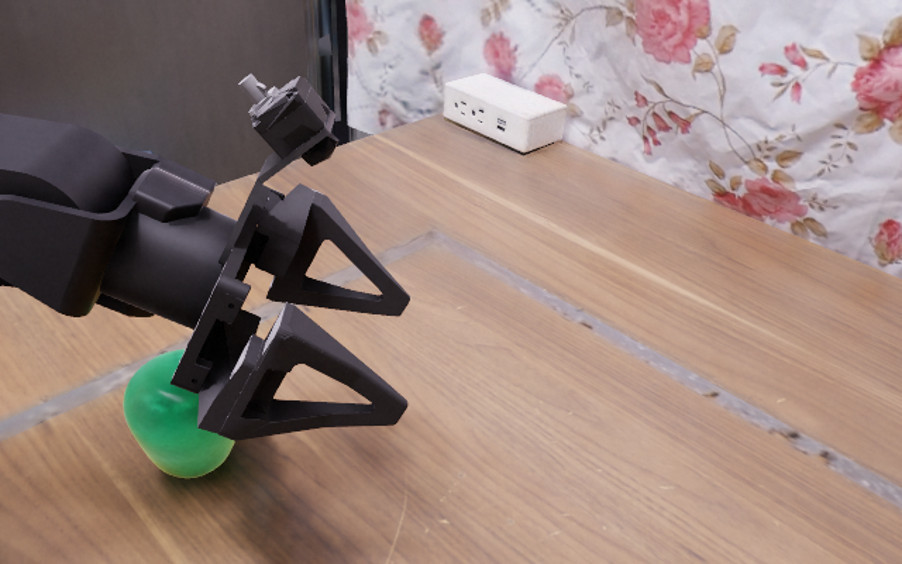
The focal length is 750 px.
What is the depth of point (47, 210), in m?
0.307
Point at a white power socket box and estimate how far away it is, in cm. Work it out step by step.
Location: (536, 130)
Opposite edges: (444, 91), (562, 137)
Apparent span = sqrt((562 - 444)^2 + (137 - 91)^2) = 127 px
Physical span: about 15.7 cm
Distance from the camera = focal length * physical span / apparent span = 750 * 15.7 / 127 = 92.7 cm
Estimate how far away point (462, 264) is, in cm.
68.4
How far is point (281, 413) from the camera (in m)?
0.340
